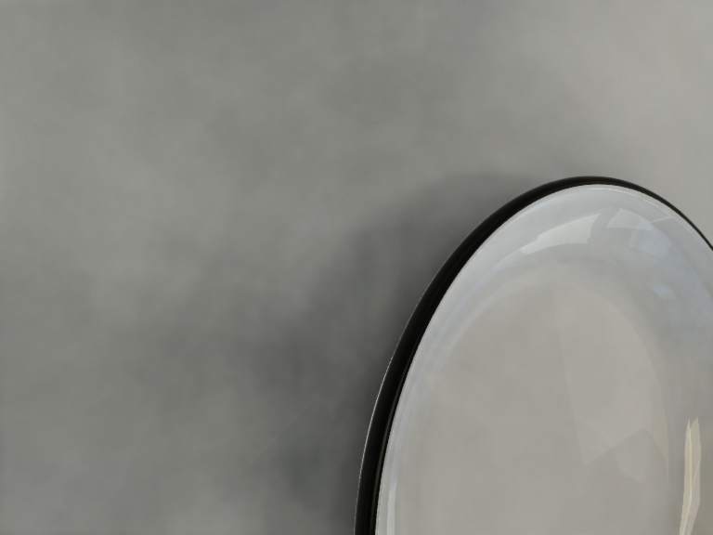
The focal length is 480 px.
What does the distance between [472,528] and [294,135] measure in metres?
0.120

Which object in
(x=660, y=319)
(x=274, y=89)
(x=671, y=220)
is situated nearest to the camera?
(x=274, y=89)

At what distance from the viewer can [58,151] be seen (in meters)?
0.103

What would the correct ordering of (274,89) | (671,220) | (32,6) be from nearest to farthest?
(32,6) → (274,89) → (671,220)

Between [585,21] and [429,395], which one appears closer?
[429,395]

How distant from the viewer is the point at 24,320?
0.321 feet

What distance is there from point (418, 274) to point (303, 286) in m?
0.038

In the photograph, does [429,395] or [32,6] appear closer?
[32,6]

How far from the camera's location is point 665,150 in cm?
22.3

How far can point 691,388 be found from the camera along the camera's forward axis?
0.189 meters

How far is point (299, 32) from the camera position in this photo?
0.438 feet

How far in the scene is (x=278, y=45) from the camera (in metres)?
0.130

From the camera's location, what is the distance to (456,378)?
0.137 m

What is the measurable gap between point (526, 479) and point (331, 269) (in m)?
0.089

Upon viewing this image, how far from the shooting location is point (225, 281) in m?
0.119

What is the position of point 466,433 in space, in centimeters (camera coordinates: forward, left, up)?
(13.8, -3.1, -4.7)

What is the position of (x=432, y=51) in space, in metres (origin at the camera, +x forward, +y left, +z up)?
(0.157, -0.025, 0.070)

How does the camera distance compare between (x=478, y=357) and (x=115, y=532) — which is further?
(x=478, y=357)

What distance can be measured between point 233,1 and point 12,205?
7.3 cm

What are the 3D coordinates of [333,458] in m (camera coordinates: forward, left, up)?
(0.130, 0.006, -0.051)

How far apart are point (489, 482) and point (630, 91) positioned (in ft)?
0.583

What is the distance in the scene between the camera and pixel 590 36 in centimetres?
20.1
